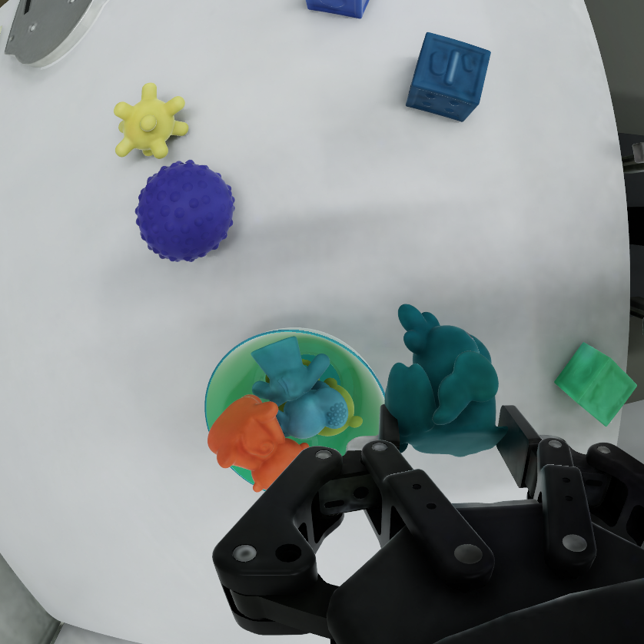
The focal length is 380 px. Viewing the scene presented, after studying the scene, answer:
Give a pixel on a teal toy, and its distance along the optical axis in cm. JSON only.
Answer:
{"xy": [454, 412], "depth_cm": 12.9}

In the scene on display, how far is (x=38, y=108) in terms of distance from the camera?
13.04 inches

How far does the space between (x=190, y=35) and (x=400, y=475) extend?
427 mm

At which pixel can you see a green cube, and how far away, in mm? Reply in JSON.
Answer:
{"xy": [592, 391], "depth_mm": 283}

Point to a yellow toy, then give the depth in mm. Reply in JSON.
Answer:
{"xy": [151, 130], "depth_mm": 278}

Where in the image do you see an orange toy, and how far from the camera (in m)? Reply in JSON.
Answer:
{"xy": [264, 452], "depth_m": 0.288}

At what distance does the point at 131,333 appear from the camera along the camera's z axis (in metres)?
0.38

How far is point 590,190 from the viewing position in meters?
0.29

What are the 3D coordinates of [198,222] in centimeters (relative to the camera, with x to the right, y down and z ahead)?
(-9.3, -7.5, 27.0)

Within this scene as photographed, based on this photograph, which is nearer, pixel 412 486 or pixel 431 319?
pixel 412 486

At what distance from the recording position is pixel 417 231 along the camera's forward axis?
32.4 cm

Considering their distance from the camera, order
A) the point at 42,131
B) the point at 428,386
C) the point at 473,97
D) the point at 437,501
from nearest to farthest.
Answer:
the point at 437,501, the point at 428,386, the point at 473,97, the point at 42,131

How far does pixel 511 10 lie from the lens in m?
0.26

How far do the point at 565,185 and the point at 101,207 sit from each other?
0.47 metres

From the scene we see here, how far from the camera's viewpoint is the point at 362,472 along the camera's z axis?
0.11m

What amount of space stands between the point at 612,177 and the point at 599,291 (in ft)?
0.40

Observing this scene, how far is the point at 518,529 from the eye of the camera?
75mm

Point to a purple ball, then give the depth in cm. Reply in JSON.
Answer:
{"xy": [177, 197], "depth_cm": 25.9}

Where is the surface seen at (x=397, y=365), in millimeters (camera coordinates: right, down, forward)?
(31, 18, 155)

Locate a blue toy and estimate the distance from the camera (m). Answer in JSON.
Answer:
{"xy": [313, 410], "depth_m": 0.302}

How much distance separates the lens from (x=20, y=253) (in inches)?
14.72

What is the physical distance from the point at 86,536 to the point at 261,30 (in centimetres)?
72.1

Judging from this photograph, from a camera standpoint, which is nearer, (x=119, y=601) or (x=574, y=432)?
(x=574, y=432)
